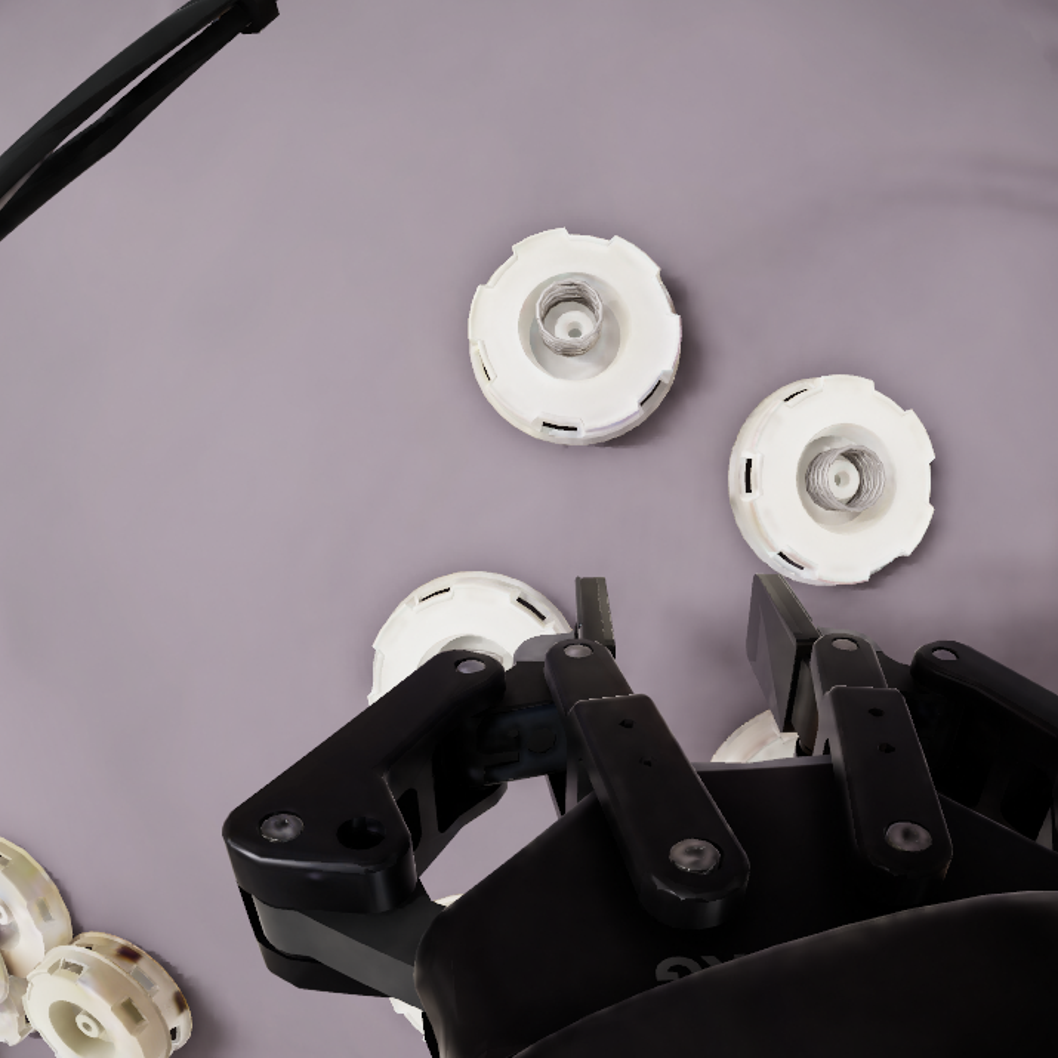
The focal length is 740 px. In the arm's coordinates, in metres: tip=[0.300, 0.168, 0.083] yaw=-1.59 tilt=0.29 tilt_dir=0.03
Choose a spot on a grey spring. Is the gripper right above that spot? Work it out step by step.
Grey spring: at (827, 505)
Where the gripper would land: (654, 589)
Error right in the image ~ 0.050 m
Error up in the image ~ 0.026 m
Image right, in the arm's axes = (cos(yaw), sin(yaw)) = (cos(-1.59), sin(-1.59)) = (-0.019, -1.000)
Image up, in the arm's axes = (-sin(yaw), cos(yaw)) = (1.000, -0.019)
Move = error right * image right + error up * image up = 0.050 * (-0.019, -1.000) + 0.026 * (1.000, -0.019) = (0.025, -0.050) m
New position = tip + move = (0.300, 0.168) + (0.025, -0.050) = (0.325, 0.118) m
Length of the move = sqrt(0.025**2 + (-0.050)**2) = 0.056 m
Lined up (within 0.02 m)? 0.056 >= 0.02, so no
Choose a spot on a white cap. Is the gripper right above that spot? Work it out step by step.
White cap: at (827, 410)
Where the gripper would land: (654, 589)
Error right in the image ~ 0.049 m
Error up in the image ~ 0.054 m
Image right, in the arm's axes = (cos(yaw), sin(yaw)) = (cos(-1.59), sin(-1.59)) = (-0.019, -1.000)
Image up, in the arm's axes = (-sin(yaw), cos(yaw)) = (1.000, -0.019)
Move = error right * image right + error up * image up = 0.049 * (-0.019, -1.000) + 0.054 * (1.000, -0.019) = (0.053, -0.050) m
New position = tip + move = (0.300, 0.168) + (0.053, -0.050) = (0.353, 0.118) m
Length of the move = sqrt(0.053**2 + (-0.050)**2) = 0.073 m
Lined up (within 0.02 m)? 0.073 >= 0.02, so no
